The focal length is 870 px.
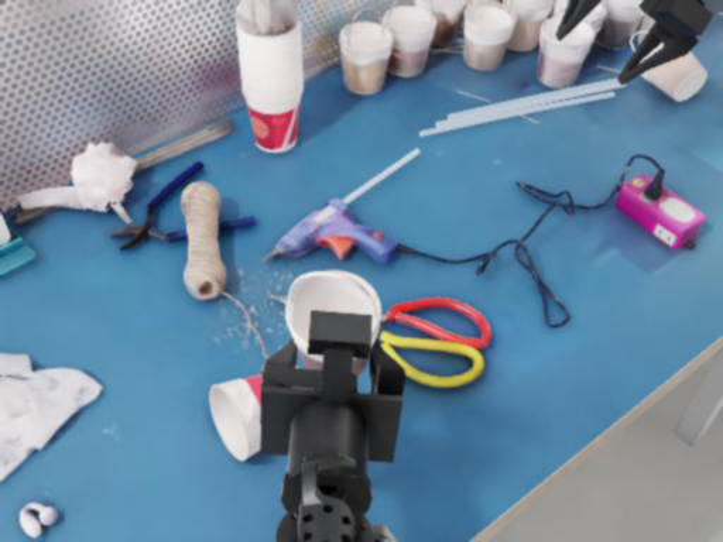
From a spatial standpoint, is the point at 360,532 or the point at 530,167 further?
the point at 530,167

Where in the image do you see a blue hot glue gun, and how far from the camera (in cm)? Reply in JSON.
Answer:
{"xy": [339, 229], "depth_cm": 99.4}

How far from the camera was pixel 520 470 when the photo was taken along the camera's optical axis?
32.18 inches

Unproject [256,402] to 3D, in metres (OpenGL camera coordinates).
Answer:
(-0.094, -0.118, -0.776)

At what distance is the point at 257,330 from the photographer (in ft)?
2.998

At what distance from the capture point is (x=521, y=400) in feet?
2.861

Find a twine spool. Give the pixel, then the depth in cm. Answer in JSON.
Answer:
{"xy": [213, 275], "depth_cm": 91.3}

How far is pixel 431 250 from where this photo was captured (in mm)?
1007

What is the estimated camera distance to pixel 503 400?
0.871 metres

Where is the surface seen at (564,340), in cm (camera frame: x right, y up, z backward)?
(21.6, -7.4, -92.7)

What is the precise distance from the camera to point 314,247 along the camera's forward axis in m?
0.992

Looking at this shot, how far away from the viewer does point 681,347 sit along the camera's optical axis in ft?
3.047

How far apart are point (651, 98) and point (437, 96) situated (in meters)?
0.308

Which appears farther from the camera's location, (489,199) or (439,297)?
(489,199)

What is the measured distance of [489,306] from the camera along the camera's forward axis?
3.128 ft

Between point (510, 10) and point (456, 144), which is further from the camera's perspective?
point (510, 10)

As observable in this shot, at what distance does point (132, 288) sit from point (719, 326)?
2.107 ft

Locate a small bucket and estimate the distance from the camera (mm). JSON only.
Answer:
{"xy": [365, 52], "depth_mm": 1142}

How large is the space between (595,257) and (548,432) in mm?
256

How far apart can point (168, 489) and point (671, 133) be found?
31.98 inches
